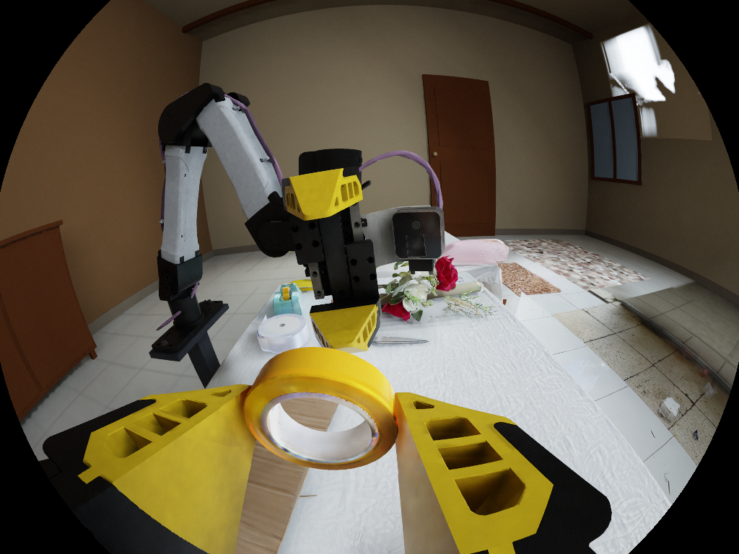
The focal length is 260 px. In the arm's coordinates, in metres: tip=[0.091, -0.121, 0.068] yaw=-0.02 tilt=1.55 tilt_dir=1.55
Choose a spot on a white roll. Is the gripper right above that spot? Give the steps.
White roll: pixel (283, 326)
Spot straight below the gripper: (363, 529)
Error right in the picture ≈ -0.134 m
Error up in the picture ≈ 0.293 m
Picture right, in the arm's axes = (cos(yaw), sin(yaw)) = (cos(-0.02), sin(-0.02)) = (1.000, -0.020)
Picture up, in the arm's axes = (-sin(yaw), cos(yaw)) = (0.020, 1.000)
Move = error right * picture right + error up * picture up = -0.134 * (1.000, -0.020) + 0.293 * (0.020, 1.000) = (-0.128, 0.296) m
Target = tip + move = (0.091, -0.121) + (-0.128, 0.296) = (-0.037, 0.175) m
Distance to move = sqrt((-0.128)^2 + 0.296^2) = 0.322 m
Lined up (within 0.02 m)? 0.322 >= 0.02, so no
